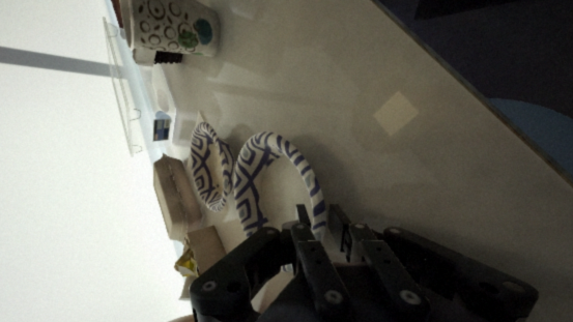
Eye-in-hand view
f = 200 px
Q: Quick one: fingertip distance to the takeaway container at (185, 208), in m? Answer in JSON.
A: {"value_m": 0.404}
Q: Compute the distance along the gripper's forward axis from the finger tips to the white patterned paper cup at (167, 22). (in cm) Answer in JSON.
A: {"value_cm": 15.1}
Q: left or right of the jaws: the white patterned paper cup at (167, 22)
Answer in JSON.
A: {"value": "left"}
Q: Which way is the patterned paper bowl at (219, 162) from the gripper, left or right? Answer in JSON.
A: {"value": "left"}
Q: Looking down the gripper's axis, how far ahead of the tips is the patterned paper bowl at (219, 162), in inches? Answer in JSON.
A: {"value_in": 8.6}
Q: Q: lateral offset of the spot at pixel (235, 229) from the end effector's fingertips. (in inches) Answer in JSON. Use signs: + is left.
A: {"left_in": 4.4}
